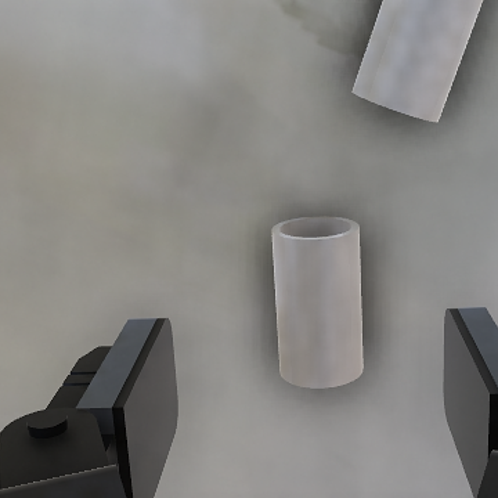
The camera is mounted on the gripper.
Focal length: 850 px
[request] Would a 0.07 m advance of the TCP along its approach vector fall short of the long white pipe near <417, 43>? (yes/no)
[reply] no
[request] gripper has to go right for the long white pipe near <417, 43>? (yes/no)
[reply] yes
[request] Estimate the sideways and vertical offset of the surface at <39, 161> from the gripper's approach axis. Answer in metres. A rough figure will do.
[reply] Shift 0.06 m to the left and 0.03 m up.
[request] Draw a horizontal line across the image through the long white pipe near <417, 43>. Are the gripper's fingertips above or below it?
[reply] In the image, the gripper's fingertips are below the long white pipe near <417, 43>.
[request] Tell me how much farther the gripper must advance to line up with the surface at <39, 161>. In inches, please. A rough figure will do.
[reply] Around 2 in forward.
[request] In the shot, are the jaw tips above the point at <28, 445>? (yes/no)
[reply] Yes.
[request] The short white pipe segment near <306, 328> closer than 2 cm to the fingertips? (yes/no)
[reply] no
